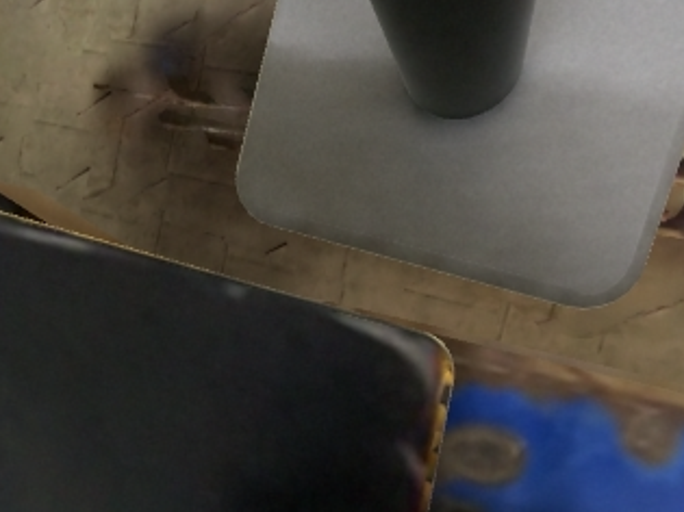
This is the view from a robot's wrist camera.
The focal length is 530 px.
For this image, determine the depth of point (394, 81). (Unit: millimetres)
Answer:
617 mm.
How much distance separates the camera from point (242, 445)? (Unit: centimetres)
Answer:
9 cm.
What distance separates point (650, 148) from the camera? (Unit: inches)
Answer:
22 in.
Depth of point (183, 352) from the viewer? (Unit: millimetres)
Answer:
96 mm.
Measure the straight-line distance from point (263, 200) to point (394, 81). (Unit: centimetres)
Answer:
20 cm.
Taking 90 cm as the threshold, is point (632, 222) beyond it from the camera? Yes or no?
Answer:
No.
